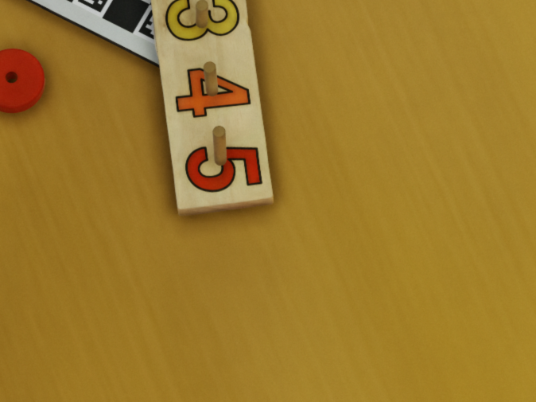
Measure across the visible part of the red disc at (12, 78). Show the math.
Physical span ≈ 3.8 cm
Edge pixels: (12, 48), (12, 113)
Span in pixels = 113 − 48 = 65 px
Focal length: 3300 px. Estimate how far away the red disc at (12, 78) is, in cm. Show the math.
Depth = focal length × physical span ÷ span in pixels = 3300 × 3.8 ÷ 65 = 192.9 cm
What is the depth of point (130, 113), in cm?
186.8
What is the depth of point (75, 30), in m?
1.888
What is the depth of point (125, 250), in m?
1.835
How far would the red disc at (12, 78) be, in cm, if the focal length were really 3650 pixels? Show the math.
Depth = focal length × physical span ÷ span in pixels = 3650 × 3.8 ÷ 65 = 213.4 cm
